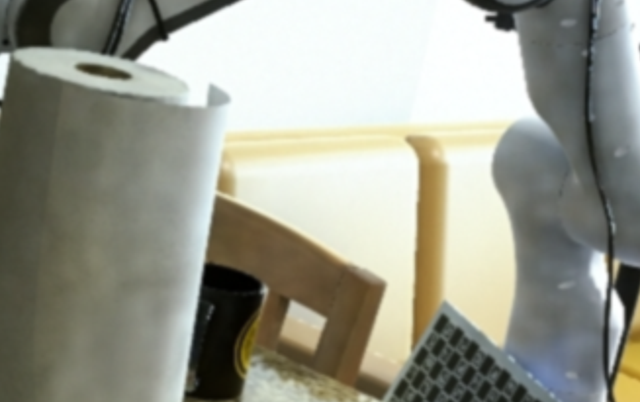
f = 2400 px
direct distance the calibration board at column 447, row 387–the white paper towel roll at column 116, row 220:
0.72 m
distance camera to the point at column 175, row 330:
1.85 m
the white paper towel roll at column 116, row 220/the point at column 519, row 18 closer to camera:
the white paper towel roll at column 116, row 220
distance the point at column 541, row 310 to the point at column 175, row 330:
0.59 m
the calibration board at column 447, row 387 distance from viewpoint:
2.44 m
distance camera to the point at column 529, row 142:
2.37 m
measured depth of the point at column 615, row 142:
2.26 m
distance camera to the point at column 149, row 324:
1.83 m
